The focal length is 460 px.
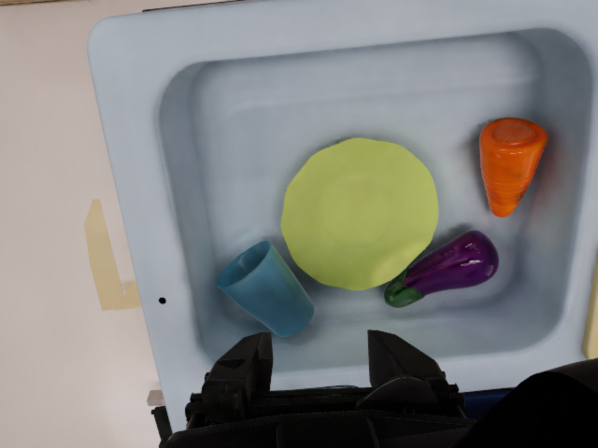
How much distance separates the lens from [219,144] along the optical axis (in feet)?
0.820

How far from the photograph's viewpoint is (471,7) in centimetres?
17.9

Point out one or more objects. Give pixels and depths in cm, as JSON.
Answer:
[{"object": "orange carrot", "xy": [519, 159], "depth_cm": 21.9}, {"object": "purple eggplant", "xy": [433, 272], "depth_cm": 25.0}, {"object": "blue cup", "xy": [279, 301], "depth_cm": 24.6}, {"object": "lime green plate", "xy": [370, 190], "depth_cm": 25.4}]

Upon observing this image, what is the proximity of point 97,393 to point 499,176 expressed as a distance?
0.398 meters

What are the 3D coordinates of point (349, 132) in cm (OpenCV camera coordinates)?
(2.7, -4.9, 24.6)

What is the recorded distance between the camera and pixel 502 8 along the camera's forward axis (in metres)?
0.179

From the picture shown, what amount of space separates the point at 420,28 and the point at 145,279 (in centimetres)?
16.4

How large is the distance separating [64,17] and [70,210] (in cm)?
14.4

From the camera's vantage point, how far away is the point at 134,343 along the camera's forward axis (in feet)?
1.360

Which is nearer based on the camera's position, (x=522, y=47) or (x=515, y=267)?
(x=522, y=47)

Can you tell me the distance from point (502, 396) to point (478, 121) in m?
0.143

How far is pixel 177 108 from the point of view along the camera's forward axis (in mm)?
218

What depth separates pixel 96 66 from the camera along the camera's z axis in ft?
0.621

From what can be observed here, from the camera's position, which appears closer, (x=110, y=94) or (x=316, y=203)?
(x=110, y=94)

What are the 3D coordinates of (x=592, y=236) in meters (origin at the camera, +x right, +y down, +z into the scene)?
(0.133, 0.006, 0.210)

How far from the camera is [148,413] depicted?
0.441 meters

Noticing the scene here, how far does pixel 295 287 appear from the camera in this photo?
0.830ft

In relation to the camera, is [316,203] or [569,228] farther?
[316,203]
